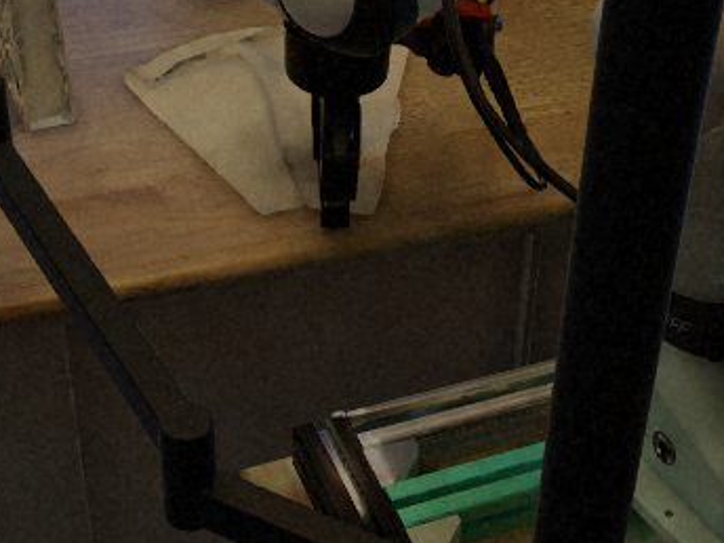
Q: What's the distance from my viewpoint to point 240,104 in m? No need to be exact.
A: 1.4 m
Q: Tell me how far into the scene point 49,158 sits, measured from the camera. Report lengths in m. No need to be exact.
A: 1.4 m
Q: Which is the closer of the two, point 506,276 or point 443,409?
A: point 443,409
Q: What's the depth to point 529,255 in m? No need to be exact.
A: 1.4 m
Q: i need the depth for point 438,83
Report lengths in m. No need to be exact.
A: 1.5 m
Q: Compute the norm of the vector from point 240,104 to point 443,409. Report lengths in m. No need to be exact.
A: 0.4 m
Q: Tell me how far it is between point 49,158 and point 506,276. Report lengths in m. No need to be exact.
A: 0.4 m
Q: Quick check: how far is point 62,339 from point 438,83 in m? No need to be exact.
A: 0.4 m
